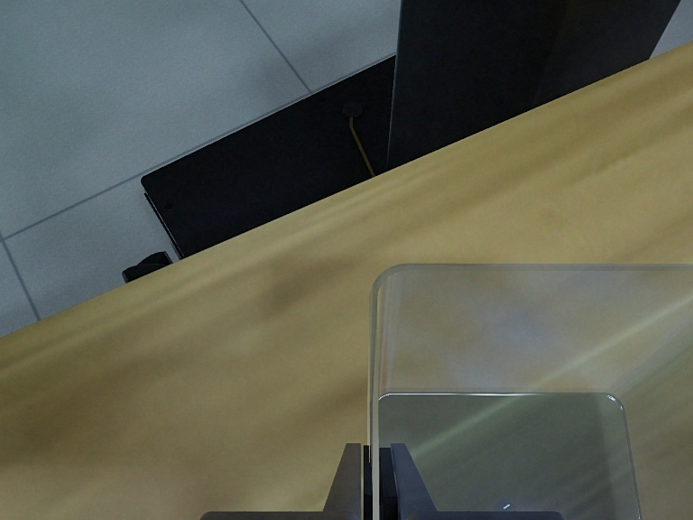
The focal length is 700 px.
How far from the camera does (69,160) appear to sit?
1264mm

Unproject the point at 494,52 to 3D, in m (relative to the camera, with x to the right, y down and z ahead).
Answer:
(0.092, -0.128, 0.432)

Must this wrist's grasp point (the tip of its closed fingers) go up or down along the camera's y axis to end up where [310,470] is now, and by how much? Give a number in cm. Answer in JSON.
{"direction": "down", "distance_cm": 2.8}

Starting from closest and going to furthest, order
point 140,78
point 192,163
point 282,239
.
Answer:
point 282,239 < point 192,163 < point 140,78

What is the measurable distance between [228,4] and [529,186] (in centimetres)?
122.3

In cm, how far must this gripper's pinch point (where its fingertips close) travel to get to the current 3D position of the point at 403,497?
4.5

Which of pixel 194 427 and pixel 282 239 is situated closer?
pixel 194 427

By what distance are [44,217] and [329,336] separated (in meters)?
1.026

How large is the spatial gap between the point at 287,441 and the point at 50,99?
1.209 metres

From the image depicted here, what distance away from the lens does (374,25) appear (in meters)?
1.411

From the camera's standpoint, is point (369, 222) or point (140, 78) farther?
point (140, 78)

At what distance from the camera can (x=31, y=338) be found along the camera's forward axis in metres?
0.325

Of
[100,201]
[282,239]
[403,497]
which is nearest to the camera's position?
[403,497]

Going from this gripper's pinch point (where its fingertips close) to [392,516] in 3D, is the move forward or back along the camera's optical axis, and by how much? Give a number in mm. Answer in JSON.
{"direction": "back", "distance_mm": 41}

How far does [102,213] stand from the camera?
47.79 inches

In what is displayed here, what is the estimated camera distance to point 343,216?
0.354 metres

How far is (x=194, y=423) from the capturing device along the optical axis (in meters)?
0.307

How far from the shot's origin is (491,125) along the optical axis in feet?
1.568

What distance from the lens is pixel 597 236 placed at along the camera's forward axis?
13.74 inches

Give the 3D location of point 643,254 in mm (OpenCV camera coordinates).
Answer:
(147, -3, 344)

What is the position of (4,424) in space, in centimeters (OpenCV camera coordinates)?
(-14.8, 7.1, 30.8)

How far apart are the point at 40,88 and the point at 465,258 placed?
122.4 cm

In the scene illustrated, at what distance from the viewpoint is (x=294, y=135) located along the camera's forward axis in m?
0.958

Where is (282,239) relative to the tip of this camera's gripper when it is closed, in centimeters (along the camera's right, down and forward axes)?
(-3.9, -7.1, 16.0)

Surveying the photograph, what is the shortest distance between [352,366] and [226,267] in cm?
7.9

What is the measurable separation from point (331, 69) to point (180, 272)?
1085 millimetres

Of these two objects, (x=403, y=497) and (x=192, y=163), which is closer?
(x=403, y=497)
